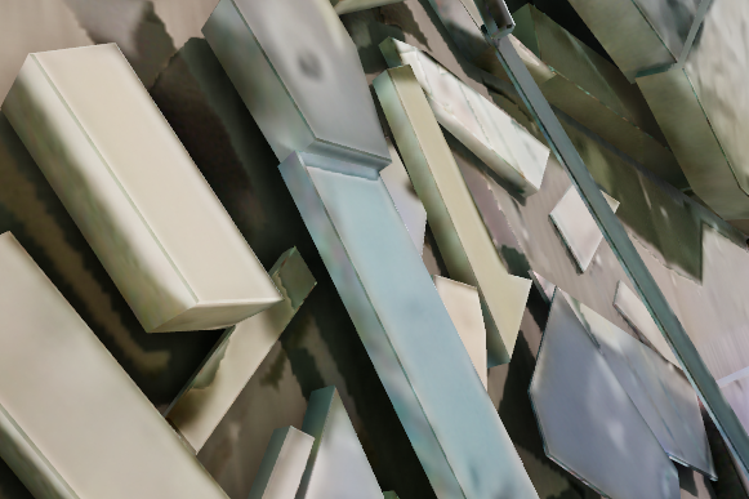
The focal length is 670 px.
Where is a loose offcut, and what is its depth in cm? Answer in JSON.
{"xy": [449, 208], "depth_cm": 23.5}
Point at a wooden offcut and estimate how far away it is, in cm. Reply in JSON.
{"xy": [182, 283], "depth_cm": 14.2}
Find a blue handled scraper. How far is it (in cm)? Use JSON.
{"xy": [607, 448], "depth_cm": 22.5}
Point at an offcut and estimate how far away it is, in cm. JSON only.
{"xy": [508, 161], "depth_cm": 27.5}
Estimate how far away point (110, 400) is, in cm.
13.0
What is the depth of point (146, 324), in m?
0.16
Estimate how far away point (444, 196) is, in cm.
23.6
